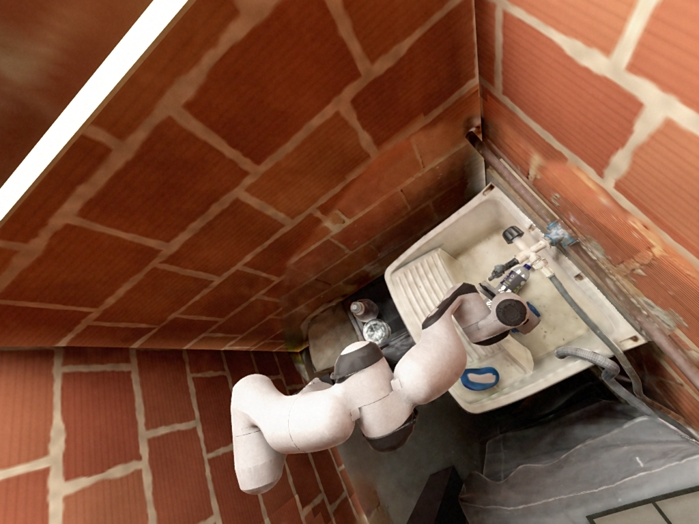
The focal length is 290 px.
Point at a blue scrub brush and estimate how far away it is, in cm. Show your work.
Position in the image: (480, 383)
Endpoints: (461, 380), (499, 377)
Span in the image = √((499 − 461)² + (380 − 377)²) = 38 px
Physical span ≈ 10.5 cm
Distance from the camera = focal length × physical span / span in the image = 290 × 10.5 / 38 = 80.1 cm
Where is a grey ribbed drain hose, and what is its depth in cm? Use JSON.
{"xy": [611, 366], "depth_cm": 67.3}
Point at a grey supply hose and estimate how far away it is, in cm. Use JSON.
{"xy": [572, 303], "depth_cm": 68.8}
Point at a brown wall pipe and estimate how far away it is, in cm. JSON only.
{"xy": [557, 237], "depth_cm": 71.2}
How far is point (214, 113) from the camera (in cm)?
51.2
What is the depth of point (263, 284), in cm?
107.3
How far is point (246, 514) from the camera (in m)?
1.053
